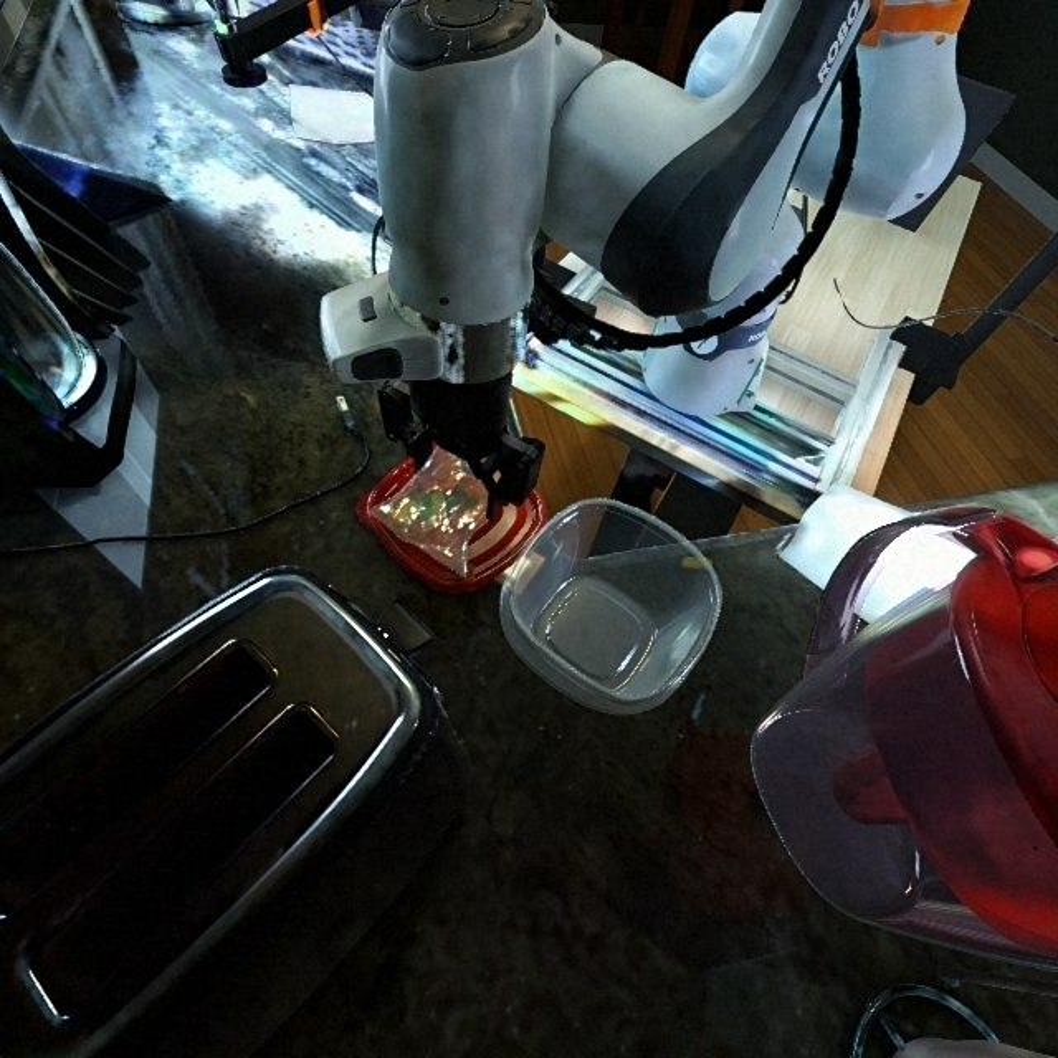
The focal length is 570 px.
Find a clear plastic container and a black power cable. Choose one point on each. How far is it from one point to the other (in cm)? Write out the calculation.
Clear plastic container: pixel (604, 620), depth: about 53.1 cm
Black power cable: pixel (343, 404), depth: about 61.5 cm
Difference in the image plane: about 34.7 cm
Depth difference = 61.5 - 53.1 = 8.4 cm
Distance = sqrt(difference in the image plane^2 + depth difference^2) = sqrt(34.7^2 + 8.4^2) = 35.7 cm
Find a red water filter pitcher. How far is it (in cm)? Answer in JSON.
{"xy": [850, 769], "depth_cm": 34.6}
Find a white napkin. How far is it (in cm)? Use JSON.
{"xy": [319, 116], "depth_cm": 95.1}
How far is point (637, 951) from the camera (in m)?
0.41
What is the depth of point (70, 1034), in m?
0.22
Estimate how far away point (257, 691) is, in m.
0.36
